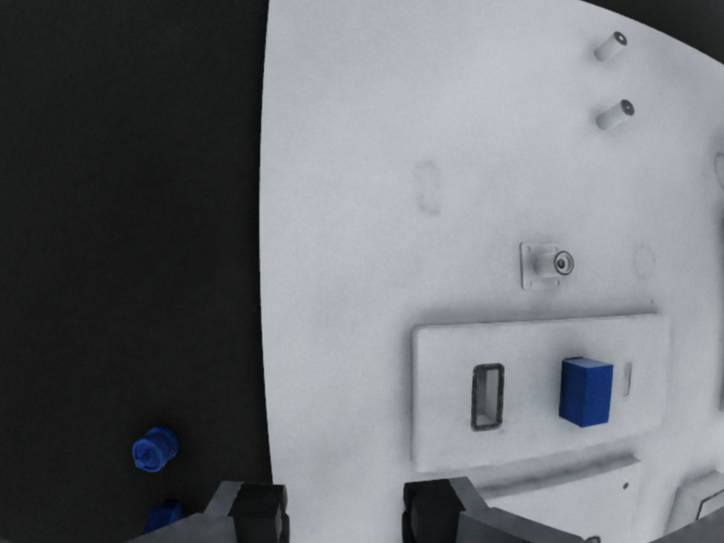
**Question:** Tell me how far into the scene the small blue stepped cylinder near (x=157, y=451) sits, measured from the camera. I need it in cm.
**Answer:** Roughly 11.3cm from the viewpoint.

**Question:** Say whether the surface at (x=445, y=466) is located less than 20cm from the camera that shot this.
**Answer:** Yes

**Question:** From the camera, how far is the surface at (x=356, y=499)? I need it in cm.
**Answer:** Depth: 12.6cm.

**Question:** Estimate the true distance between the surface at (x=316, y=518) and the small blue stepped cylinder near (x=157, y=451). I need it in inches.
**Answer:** Somewhere around 2.5in.

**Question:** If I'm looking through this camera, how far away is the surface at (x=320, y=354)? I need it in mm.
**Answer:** Roughly 128mm from the viewpoint.

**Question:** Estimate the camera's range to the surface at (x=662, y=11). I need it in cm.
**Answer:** It's 16.1cm away.

